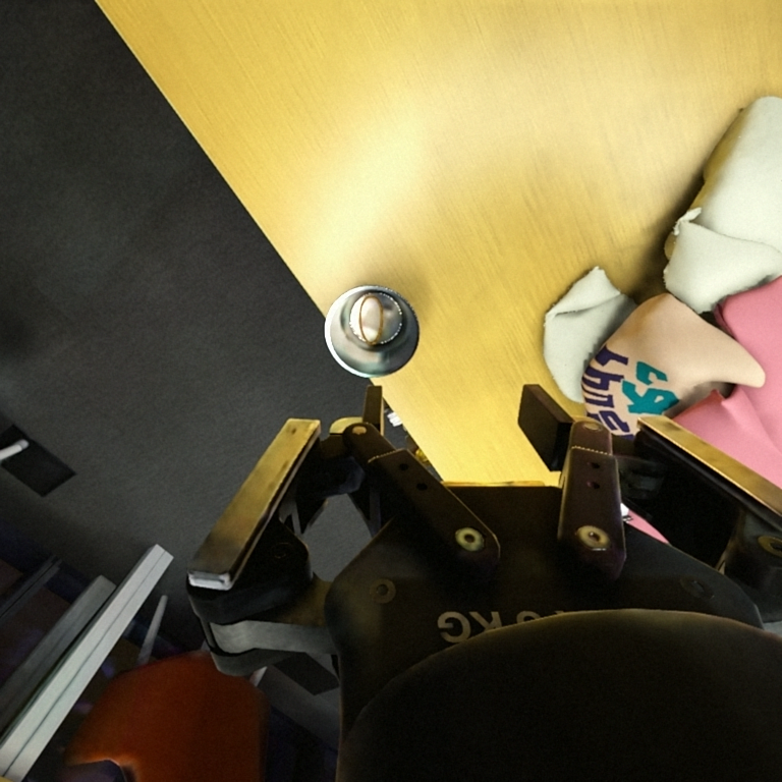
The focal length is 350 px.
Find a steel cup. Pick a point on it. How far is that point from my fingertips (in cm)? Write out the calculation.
Where the fingertips would meet: pixel (450, 398), depth ≈ 17.2 cm
Steel cup: pixel (355, 349), depth ≈ 33.8 cm
Ahead = object depth - fingertip depth = 33.8 - 17.2 = 16.6 cm
Right of the fingertips ≈ -6.2 cm
Down from the fingertips ≈ -4.3 cm
Total distance = √(ahead² + right² + down²) = √(16.6² + (-6.2)² + (-4.3)²) = 18.2 cm
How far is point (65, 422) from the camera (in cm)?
128.1
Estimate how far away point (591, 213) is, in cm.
30.1
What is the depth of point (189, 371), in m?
1.18
